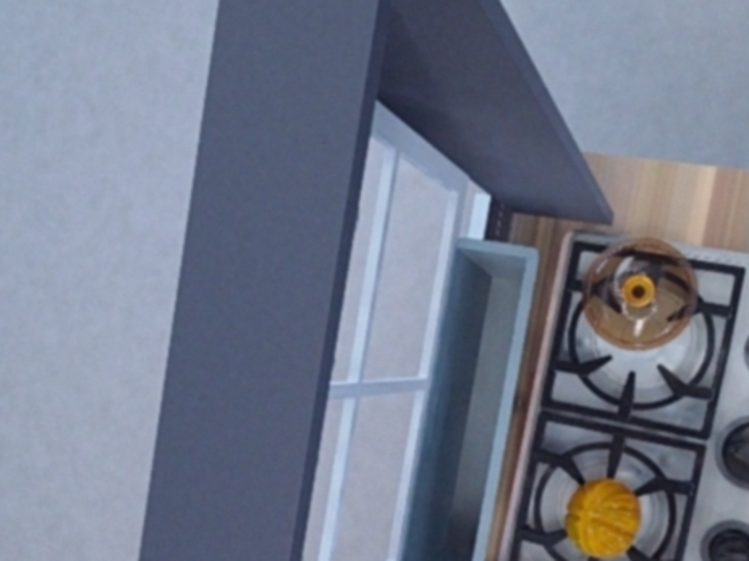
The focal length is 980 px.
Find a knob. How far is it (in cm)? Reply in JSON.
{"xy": [743, 456], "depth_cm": 74.1}
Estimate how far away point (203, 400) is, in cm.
32.6
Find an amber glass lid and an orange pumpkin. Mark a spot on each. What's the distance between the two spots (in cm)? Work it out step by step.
Amber glass lid: at (654, 290), depth ≈ 74.1 cm
Orange pumpkin: at (604, 526), depth ≈ 74.0 cm
Gap across the image ≈ 18.2 cm
Depth gap = 74.1 - 74.0 = 0.1 cm
Total distance = sqrt(gap across the image^2 + depth gap^2) = sqrt(18.2^2 + 0.1^2) = 18.2 cm
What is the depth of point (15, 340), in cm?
159.2
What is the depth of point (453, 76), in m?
0.395
